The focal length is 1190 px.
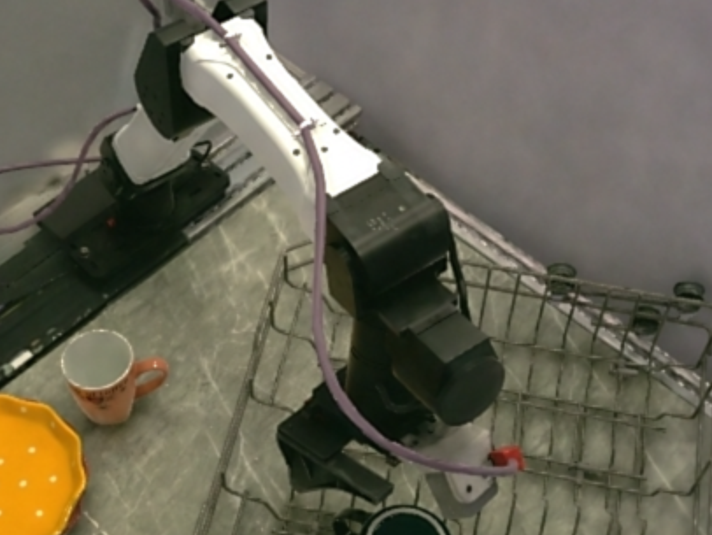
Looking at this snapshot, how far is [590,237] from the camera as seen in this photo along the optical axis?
127.6 centimetres

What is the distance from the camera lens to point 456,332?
796 mm

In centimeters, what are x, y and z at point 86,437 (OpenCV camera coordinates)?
(-26.8, 16.9, 116.4)

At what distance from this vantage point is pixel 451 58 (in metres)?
1.269

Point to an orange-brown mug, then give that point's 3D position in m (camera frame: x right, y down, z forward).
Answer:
(85, 372), at (-0.270, 0.105, 1.166)

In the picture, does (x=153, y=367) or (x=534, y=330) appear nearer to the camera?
(x=153, y=367)

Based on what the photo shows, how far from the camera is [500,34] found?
1.193m

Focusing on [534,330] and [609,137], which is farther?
[534,330]

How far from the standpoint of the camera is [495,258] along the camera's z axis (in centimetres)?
133.0

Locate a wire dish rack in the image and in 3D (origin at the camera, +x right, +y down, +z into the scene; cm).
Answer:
(639, 321), at (28.4, 5.5, 121.6)

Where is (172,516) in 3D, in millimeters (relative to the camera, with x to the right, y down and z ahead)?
(-174, 237, 1115)

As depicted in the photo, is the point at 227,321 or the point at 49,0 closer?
the point at 227,321

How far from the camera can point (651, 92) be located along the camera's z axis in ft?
3.590

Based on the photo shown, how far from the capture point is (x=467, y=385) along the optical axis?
2.616ft

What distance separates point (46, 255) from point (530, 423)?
1.812 feet

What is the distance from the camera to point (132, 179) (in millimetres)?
1168

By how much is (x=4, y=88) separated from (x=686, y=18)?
84.0 cm

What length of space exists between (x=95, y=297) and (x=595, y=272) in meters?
0.541

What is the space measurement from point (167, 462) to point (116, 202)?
0.302 metres
